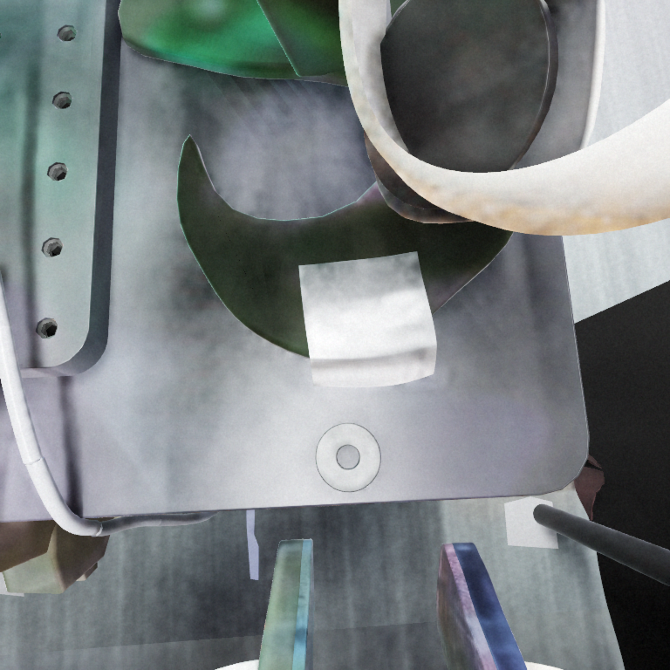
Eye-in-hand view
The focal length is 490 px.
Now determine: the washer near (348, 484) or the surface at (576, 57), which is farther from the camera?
the washer near (348, 484)

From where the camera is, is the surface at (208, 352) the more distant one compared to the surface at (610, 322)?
nope

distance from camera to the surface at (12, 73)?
162 mm

